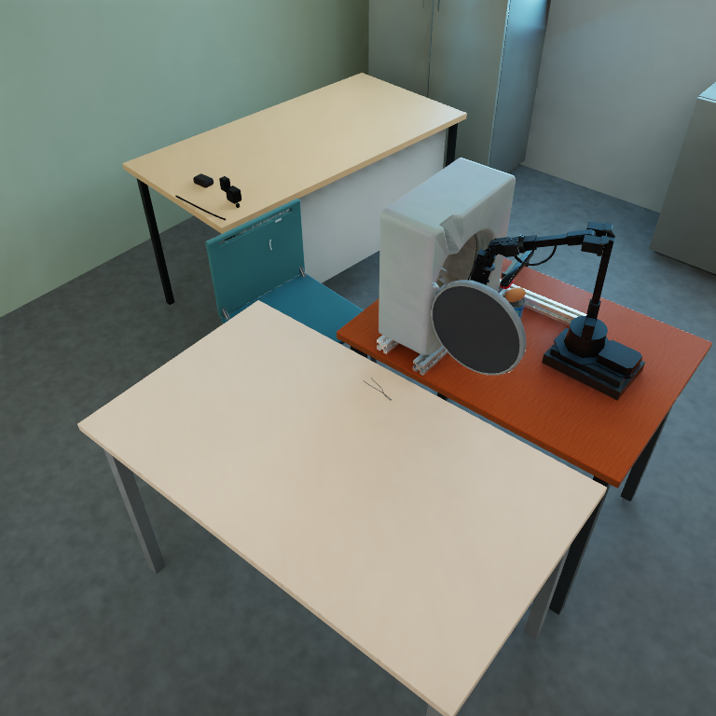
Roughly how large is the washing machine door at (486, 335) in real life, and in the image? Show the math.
True span: about 27.6 cm
Edges: (439, 289), (516, 365)
Apparent span = sqrt((516 - 439)^2 + (365 - 289)^2) = 108 px
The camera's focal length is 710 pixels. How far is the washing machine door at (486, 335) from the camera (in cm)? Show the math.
Depth = focal length * true span / apparent span = 710 * 27.6 / 108 = 181.4 cm
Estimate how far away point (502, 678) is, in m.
2.125
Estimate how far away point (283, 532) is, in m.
1.652
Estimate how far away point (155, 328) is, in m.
3.329
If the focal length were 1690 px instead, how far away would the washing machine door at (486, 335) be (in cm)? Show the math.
Depth = focal length * true span / apparent span = 1690 * 27.6 / 108 = 431.9 cm
